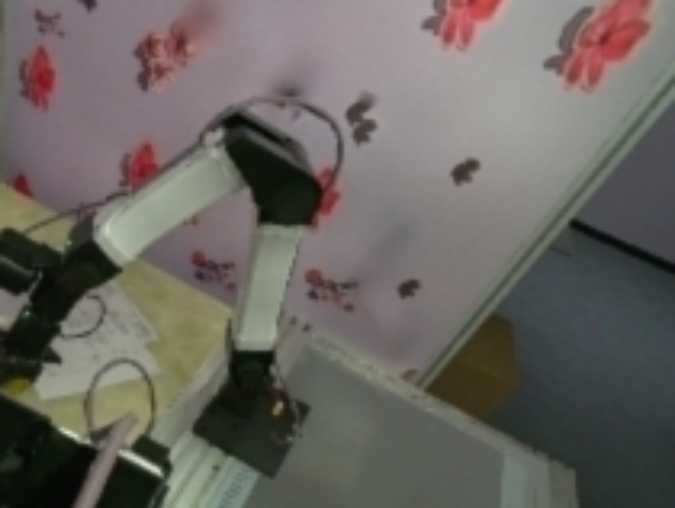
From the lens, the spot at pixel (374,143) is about 980mm away.
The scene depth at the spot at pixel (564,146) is 935mm.
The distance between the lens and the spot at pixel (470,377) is 1286mm.
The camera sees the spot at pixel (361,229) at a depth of 1032mm.
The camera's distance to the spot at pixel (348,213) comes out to 1027mm.
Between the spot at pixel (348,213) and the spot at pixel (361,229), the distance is 36mm.
